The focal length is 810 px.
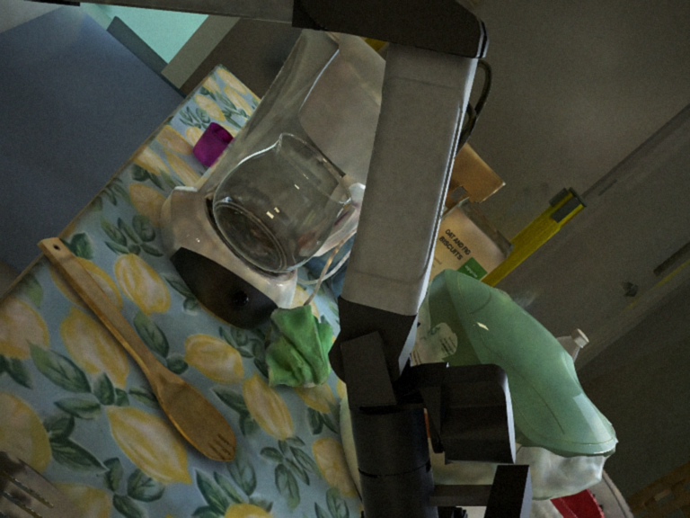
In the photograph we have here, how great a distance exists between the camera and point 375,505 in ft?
2.00

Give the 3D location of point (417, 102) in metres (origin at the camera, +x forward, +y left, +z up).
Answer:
(0.534, -0.048, 0.103)

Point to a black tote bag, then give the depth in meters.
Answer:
(469, 126), 1.808 meters

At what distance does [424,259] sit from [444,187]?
5.2 cm

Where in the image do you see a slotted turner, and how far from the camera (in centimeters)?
[55,497], 57.9 centimeters

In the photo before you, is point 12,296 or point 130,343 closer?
point 12,296

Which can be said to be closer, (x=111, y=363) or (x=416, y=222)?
(x=416, y=222)

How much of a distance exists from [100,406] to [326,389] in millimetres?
367

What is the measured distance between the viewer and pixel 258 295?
3.116 feet

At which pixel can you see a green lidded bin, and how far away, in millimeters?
(570, 426), 807 millimeters

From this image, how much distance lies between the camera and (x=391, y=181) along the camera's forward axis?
55.3 centimetres

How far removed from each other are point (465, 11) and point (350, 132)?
38.3 cm

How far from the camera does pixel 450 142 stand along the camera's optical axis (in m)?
0.54

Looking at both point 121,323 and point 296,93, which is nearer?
point 121,323

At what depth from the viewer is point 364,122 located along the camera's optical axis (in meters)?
0.86

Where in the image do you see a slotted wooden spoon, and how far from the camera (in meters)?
(177, 405), 0.751 meters

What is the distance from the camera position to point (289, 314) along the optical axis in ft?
3.11

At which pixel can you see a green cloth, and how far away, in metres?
(297, 365), 0.933 metres

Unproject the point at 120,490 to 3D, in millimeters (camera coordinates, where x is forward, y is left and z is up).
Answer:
(634, 176, -181)

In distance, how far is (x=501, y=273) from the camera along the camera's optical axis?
2527mm

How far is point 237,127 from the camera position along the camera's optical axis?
1440mm

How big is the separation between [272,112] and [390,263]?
1.457 feet
